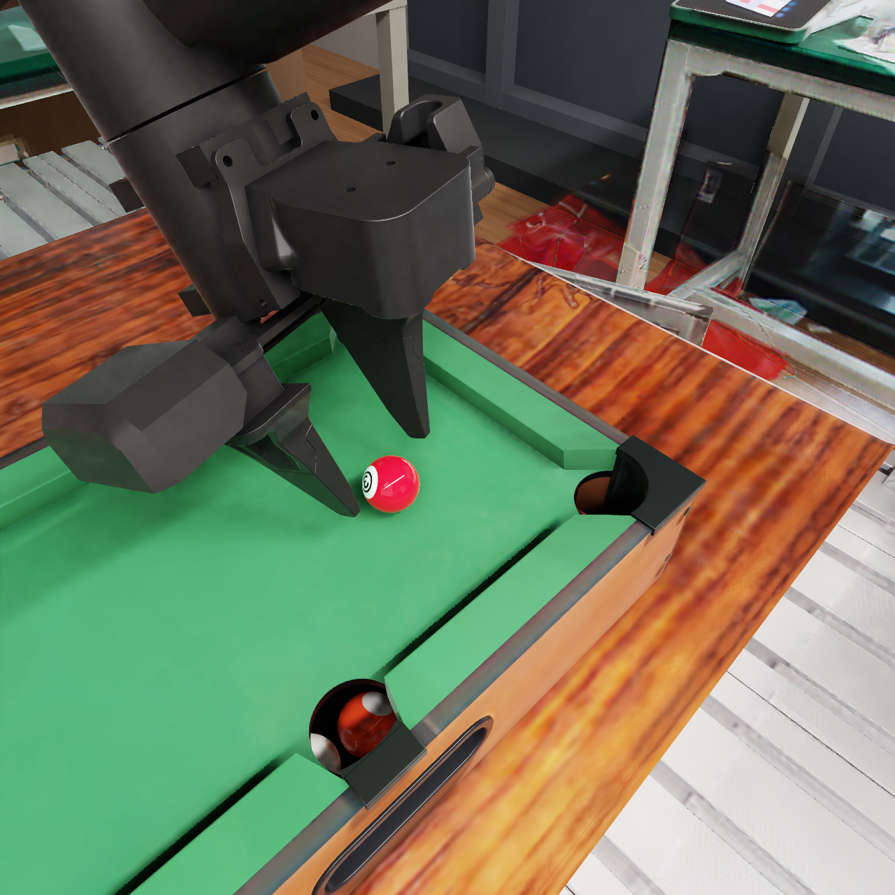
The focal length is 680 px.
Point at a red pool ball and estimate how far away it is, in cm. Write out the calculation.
Position in the image: (401, 484)
Opposite edges: (362, 483), (419, 483)
Span in pixels = 419 - 362 = 57 px
True span ≈ 2.5 cm
Depth = focal length × true span / span in pixels = 680 × 2.5 / 57 = 29.8 cm
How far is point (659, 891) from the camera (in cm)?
25.6
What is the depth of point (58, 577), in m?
0.281
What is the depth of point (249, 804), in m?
0.209
